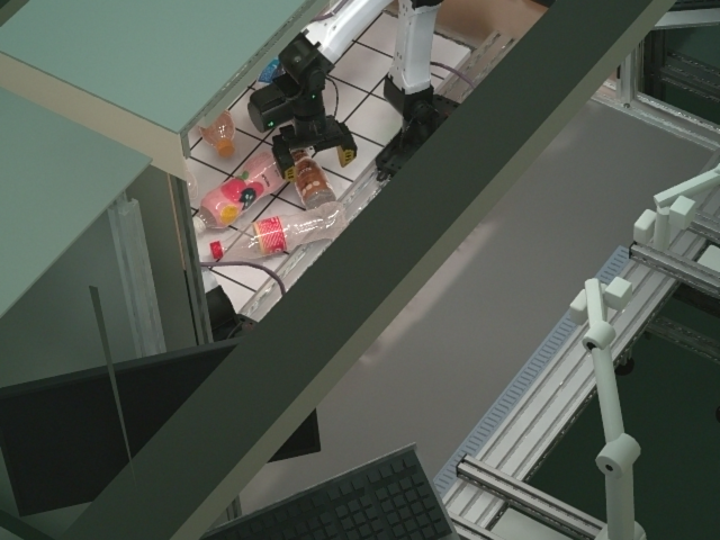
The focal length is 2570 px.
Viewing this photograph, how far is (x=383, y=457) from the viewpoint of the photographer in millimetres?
3659

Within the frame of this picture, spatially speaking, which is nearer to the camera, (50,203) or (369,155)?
(50,203)

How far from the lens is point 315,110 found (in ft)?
14.326

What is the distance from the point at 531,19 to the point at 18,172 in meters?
1.710

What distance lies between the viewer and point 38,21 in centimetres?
340.9

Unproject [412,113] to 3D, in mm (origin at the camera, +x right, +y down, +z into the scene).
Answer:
(91, -274, 4494)

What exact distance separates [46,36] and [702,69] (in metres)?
1.692

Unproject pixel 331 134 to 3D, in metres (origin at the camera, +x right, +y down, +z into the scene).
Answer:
(-0.049, -0.233, 4.415)

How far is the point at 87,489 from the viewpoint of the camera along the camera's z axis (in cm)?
355.4

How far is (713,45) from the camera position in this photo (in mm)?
4749

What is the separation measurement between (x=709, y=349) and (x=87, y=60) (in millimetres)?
2013

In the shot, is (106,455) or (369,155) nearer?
(106,455)

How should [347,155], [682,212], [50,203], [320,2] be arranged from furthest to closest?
1. [347,155]
2. [682,212]
3. [320,2]
4. [50,203]

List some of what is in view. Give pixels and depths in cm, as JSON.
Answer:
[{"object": "clear plastic bottle", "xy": [258, 237], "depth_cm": 442.7}, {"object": "pink plastic bottle", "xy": [214, 209], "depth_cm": 447.4}]

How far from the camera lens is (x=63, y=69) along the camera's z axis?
334.7 centimetres

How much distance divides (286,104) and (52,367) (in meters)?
0.768

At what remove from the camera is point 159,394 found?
11.279 ft

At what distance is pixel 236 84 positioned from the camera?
3.375 meters
